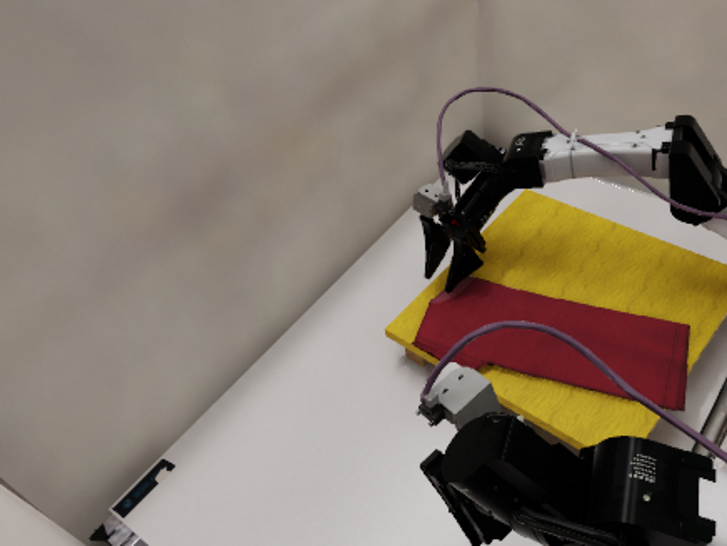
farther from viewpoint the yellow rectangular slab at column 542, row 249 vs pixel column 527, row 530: The yellow rectangular slab at column 542, row 249
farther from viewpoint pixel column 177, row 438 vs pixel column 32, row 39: Pixel column 177, row 438
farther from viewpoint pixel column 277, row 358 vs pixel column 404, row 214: Pixel column 404, row 214
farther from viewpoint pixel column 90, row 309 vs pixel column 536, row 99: Pixel column 536, row 99
